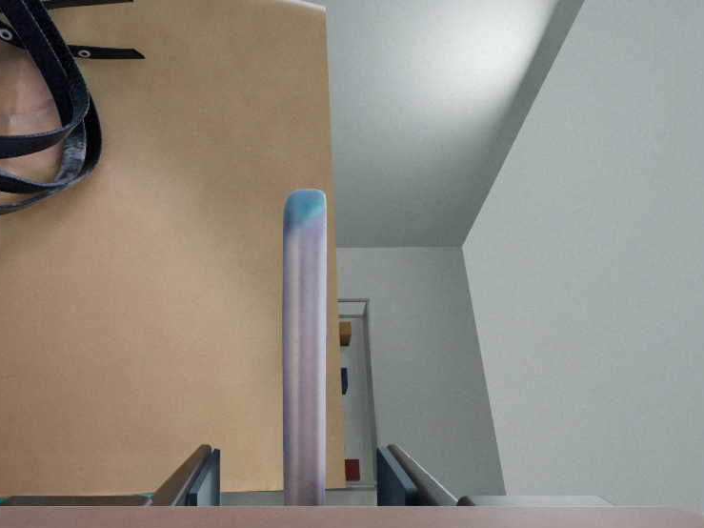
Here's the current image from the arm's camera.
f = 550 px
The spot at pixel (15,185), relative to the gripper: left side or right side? left
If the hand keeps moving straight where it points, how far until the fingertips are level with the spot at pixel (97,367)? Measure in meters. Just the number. 0.233
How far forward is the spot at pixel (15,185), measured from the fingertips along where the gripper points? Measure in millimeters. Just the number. 210
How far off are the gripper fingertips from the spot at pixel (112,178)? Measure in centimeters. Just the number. 36.5
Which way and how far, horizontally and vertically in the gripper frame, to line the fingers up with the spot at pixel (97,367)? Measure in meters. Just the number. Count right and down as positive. -0.144, -0.014
